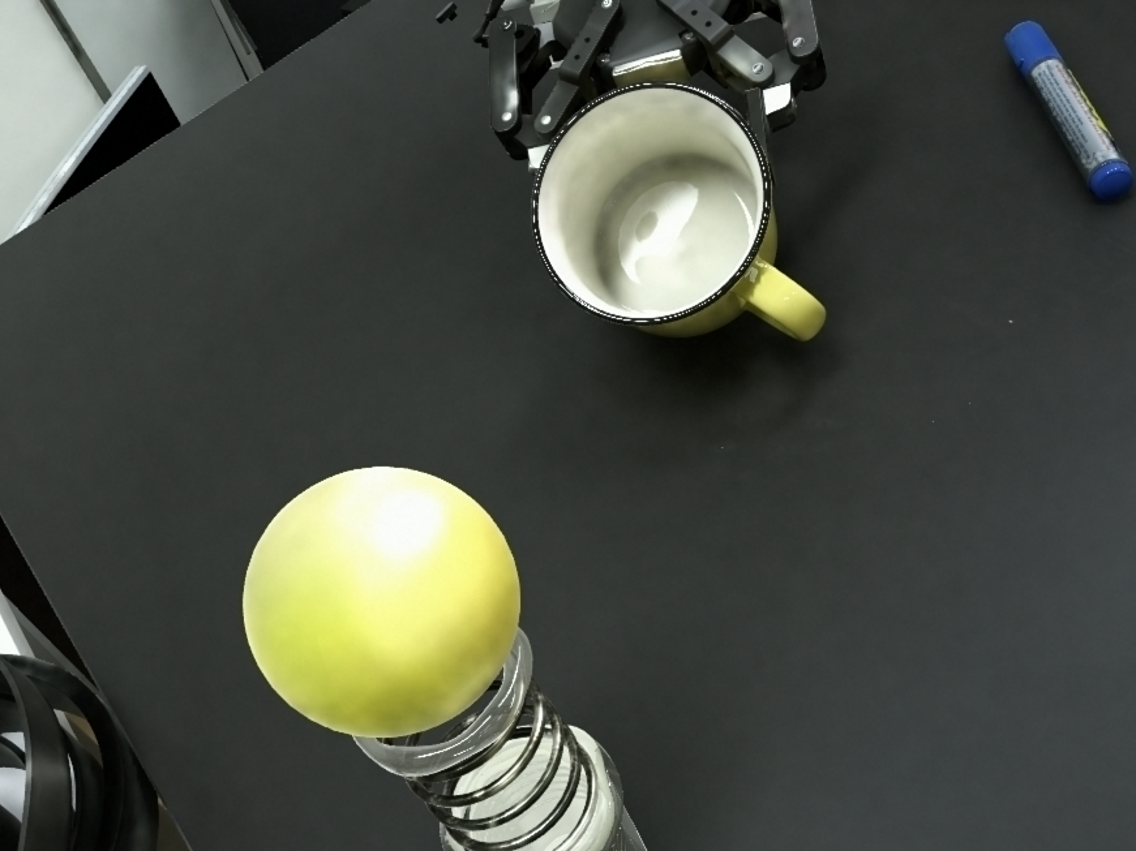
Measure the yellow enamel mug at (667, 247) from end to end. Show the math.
Real size ≈ 10.9 cm
Endpoints: (607, 92), (702, 334)
Size in pixels = √((702 - 607)² + (334 - 92)²) = 260 px
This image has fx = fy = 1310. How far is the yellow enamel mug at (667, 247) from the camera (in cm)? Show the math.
Distance = focal length · real size / size in pixels = 1310 · 10.9 / 260 = 54.9 cm
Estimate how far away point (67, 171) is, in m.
1.368
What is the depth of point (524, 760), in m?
0.348
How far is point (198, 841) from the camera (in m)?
0.502
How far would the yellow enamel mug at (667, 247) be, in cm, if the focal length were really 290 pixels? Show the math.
Distance = focal length · real size / size in pixels = 290 · 10.9 / 260 = 12.2 cm
